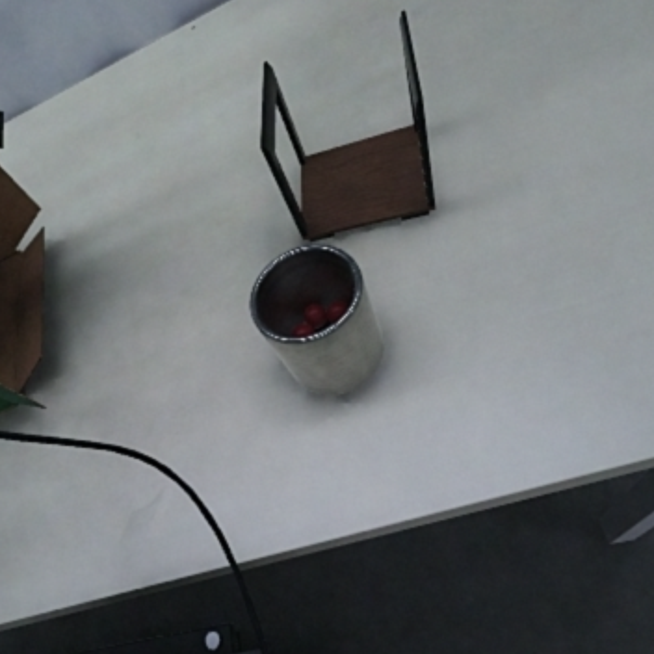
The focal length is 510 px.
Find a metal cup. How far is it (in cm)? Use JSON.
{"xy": [324, 361], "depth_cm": 30.8}
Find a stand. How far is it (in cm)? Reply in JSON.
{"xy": [335, 203], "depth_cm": 42.5}
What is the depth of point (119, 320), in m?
0.47
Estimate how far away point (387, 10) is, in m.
0.53
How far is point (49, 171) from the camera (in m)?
0.65
